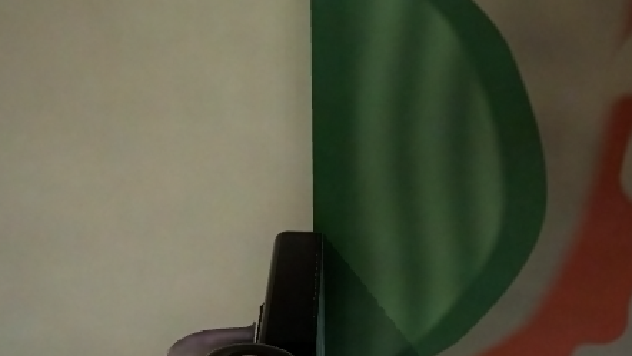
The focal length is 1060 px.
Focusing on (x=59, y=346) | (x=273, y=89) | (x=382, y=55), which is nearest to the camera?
(x=382, y=55)

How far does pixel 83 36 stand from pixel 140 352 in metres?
0.064

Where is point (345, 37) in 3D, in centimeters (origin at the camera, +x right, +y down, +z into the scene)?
(0.4, -1.9, 14.4)

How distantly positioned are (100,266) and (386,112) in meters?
0.080

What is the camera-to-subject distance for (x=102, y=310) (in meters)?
0.207

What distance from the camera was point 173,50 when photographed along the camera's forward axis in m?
0.188

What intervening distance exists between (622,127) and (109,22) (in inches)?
3.56

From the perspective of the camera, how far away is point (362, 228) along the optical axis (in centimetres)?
15.5

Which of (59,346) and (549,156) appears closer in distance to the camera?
(549,156)

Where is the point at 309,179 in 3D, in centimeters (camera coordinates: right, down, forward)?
(-0.1, 0.0, 19.6)

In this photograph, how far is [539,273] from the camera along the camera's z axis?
15.7cm

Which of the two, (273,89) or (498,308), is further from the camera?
(273,89)

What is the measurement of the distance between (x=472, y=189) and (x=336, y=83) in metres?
0.025

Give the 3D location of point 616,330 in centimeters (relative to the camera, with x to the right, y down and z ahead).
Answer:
(4.5, 2.3, 16.0)

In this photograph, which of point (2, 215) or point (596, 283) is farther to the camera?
point (2, 215)

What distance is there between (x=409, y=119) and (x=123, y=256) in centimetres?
7.7

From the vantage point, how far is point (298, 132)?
0.192 meters

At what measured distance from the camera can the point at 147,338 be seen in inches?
8.23

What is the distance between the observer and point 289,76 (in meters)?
0.189

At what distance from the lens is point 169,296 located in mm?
205

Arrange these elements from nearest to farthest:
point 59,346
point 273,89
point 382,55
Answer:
point 382,55, point 273,89, point 59,346

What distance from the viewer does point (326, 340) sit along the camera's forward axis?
162mm

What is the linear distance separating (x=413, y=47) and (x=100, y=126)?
72 mm
